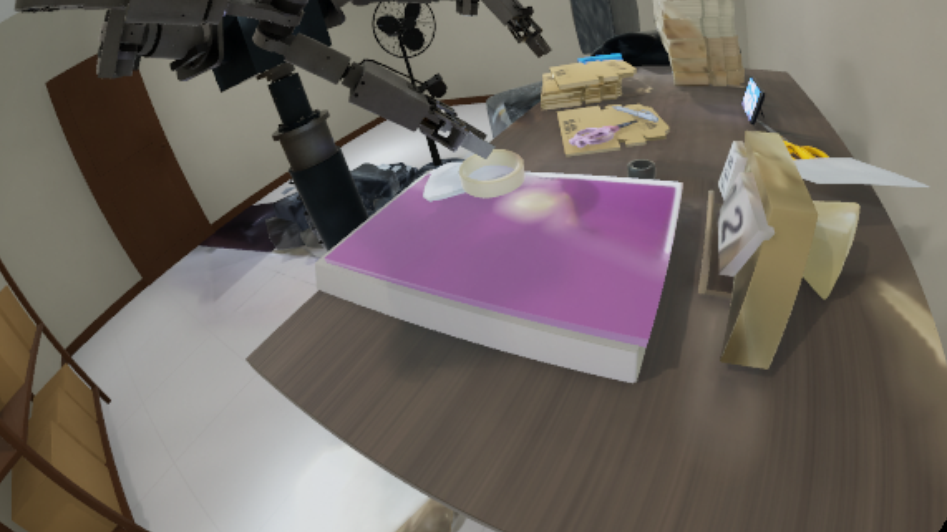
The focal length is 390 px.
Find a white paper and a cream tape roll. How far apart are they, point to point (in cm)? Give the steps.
White paper: pixel (873, 176), depth ≈ 29.7 cm
Cream tape roll: pixel (480, 186), depth ≈ 50.6 cm
Offset across the image ≈ 51.2 cm
Depth offset = 50.6 - 29.7 = 20.9 cm
Total distance = √(offset across the image² + depth offset²) = √(51.2² + 20.9²) = 55.3 cm
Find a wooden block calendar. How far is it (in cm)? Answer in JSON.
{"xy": [783, 254], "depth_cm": 24.0}
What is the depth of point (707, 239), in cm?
36.6
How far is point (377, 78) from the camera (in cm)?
42.1
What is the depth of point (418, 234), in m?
0.48
